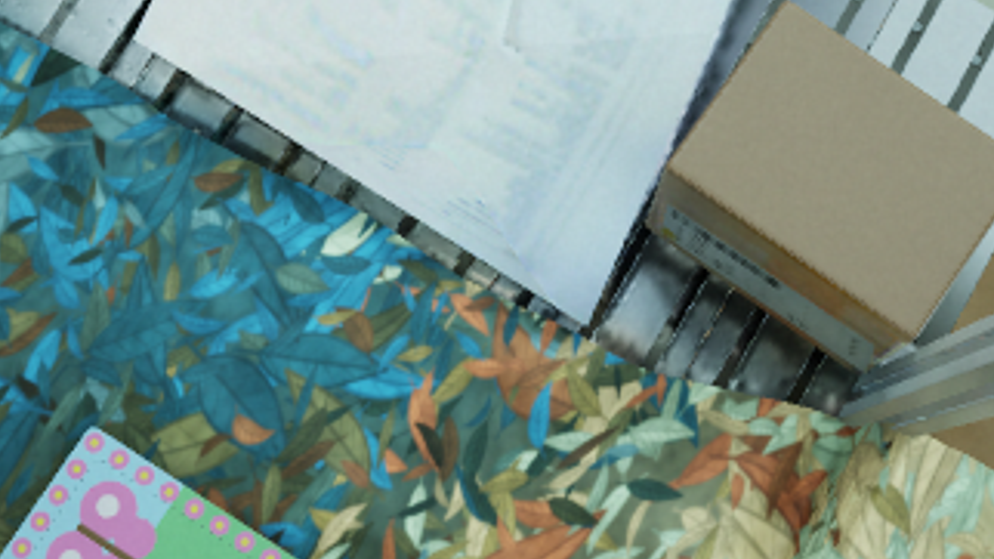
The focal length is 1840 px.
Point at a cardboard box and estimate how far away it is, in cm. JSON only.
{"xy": [791, 140], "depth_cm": 91.2}
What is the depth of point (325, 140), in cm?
101.7
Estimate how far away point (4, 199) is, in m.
1.045
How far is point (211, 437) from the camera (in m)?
1.013
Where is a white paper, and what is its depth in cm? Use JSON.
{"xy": [535, 88], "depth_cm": 102.3}
